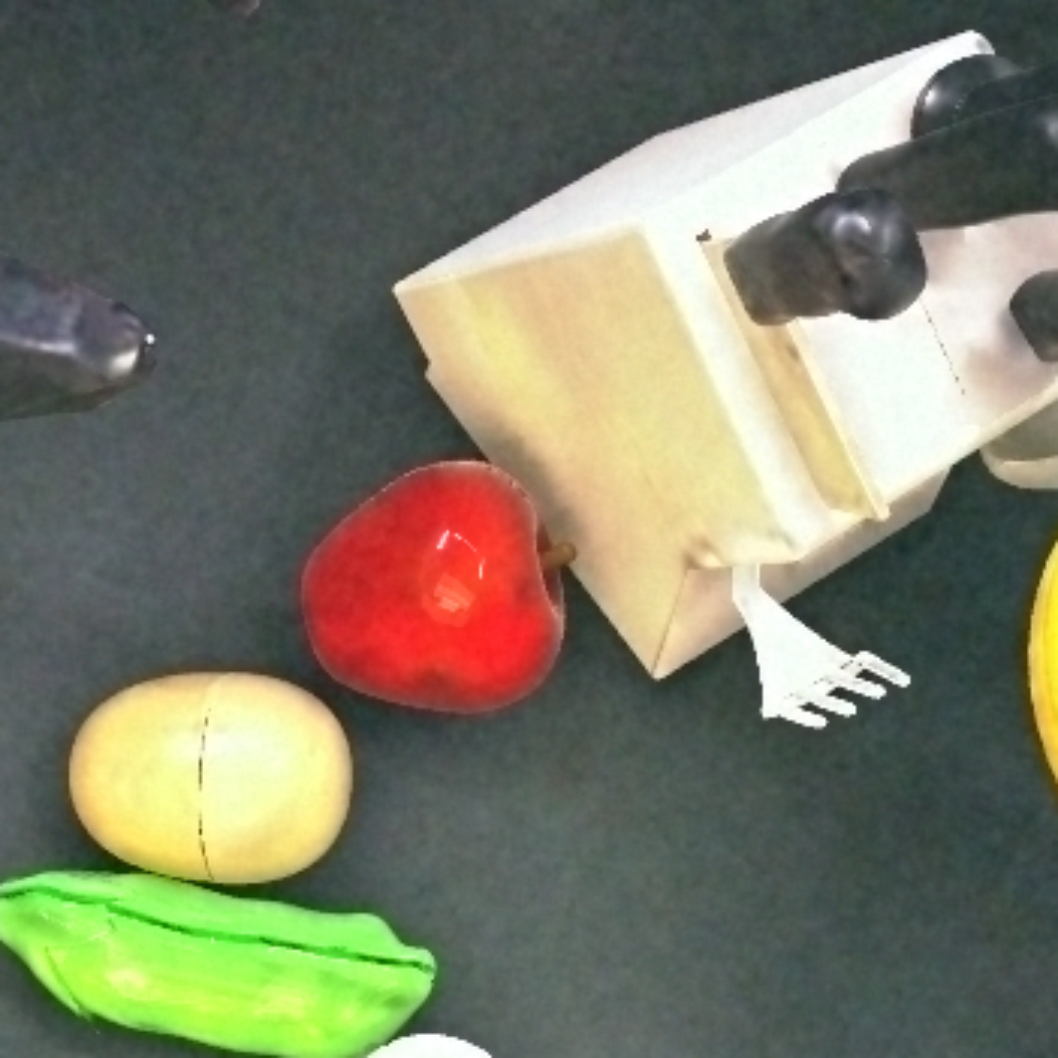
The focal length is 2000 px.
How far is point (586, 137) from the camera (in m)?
0.49
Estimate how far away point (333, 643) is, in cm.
41.2
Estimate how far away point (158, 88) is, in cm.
50.0
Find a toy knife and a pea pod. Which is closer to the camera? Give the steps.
Toy knife: pixel (866, 266), depth: about 25.9 cm
Pea pod: pixel (164, 987), depth: about 39.4 cm
Compare the depths: 25.9 < 39.4
Closer: toy knife
